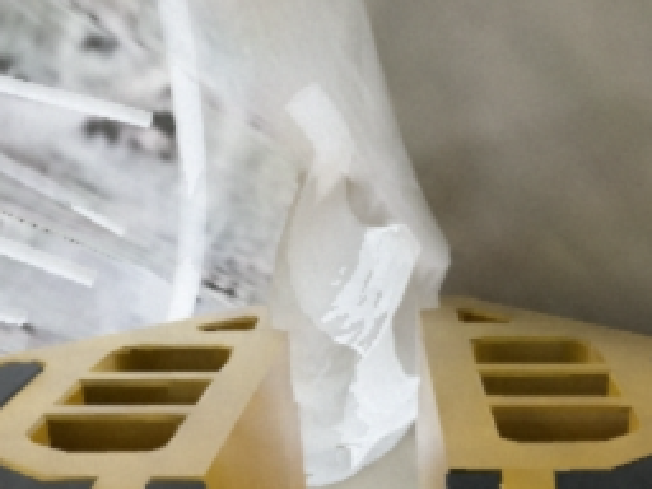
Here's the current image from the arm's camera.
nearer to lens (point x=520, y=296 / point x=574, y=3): point x=574, y=3
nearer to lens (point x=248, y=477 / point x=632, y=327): point x=248, y=477
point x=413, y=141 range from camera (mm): 163
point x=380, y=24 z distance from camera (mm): 156
